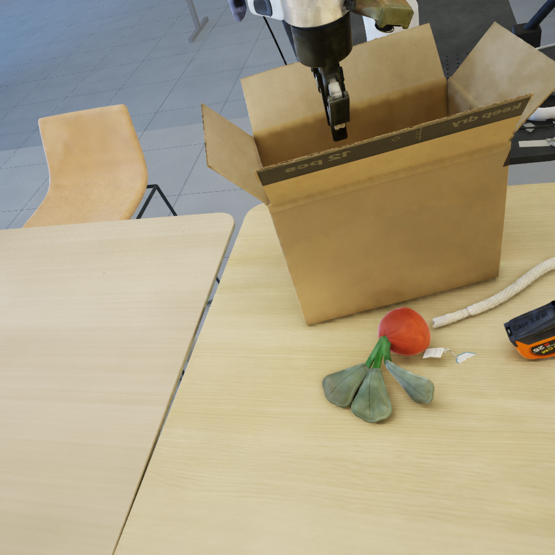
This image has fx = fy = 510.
Please identify which of the seat at (87,163) and the brown cardboard box at (397,205) is nearest the camera. The brown cardboard box is the nearer one.
Which is farther away in this picture, the spot at pixel (117,337) or the white rope at (528,279)? That would be the spot at pixel (117,337).
distance from camera to the spot at pixel (522,233)? Answer in cm. Its depth is about 90.8 cm.
Let me know whether the spot at pixel (272,420) is farther from the camera than 100 cm. No
